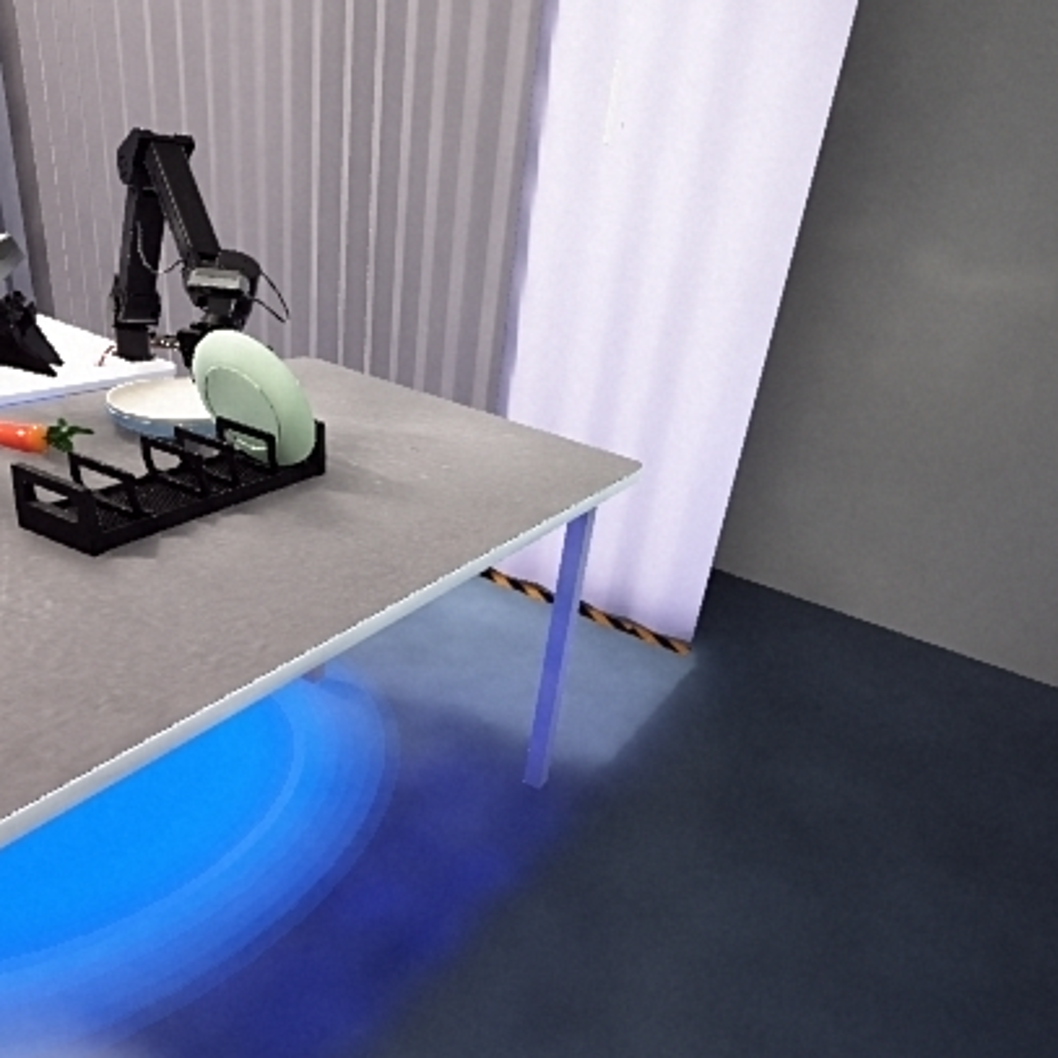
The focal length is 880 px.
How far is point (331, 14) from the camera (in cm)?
233.1
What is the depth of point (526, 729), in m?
2.165
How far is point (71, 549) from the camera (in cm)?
100.7
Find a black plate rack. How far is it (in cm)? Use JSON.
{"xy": [172, 490], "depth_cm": 116.4}
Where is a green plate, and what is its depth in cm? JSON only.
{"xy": [271, 406], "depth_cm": 117.5}
